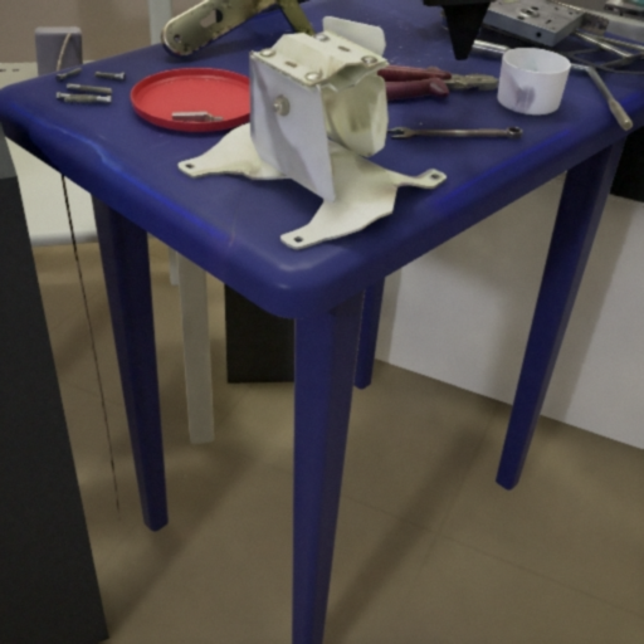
(1) is the surface at (531, 376) more distant from the lens than the red handled pliers at pixel (413, 81)
Solution: Yes
(2) How much more depth does the silver combination spanner at pixel (515, 133) have than the white metal bracket at pixel (284, 132)?
Solution: 12.5 cm
(3) I need to know if the white plastic cup at pixel (536, 76) is closer than 40 cm to the camera.
Solution: No
(4) How far away does the surface at (601, 279) sit from the point where this was shot?
Solution: 133.6 cm
